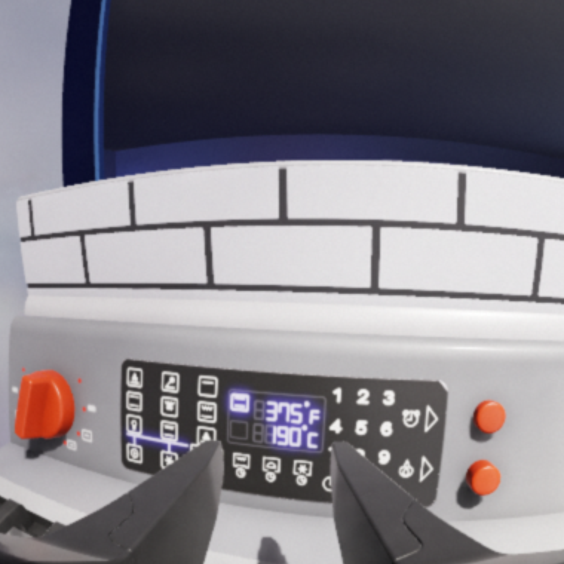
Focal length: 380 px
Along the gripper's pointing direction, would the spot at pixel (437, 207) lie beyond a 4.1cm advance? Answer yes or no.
yes
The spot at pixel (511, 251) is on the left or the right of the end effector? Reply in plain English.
From what I can see, right.
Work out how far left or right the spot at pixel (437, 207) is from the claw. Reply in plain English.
Looks like 6.6cm to the right.
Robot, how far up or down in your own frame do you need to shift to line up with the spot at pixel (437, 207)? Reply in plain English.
Target offset 7.2cm up.
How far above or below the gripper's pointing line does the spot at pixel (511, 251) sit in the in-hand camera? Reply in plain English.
The spot at pixel (511, 251) is 5.4cm up.
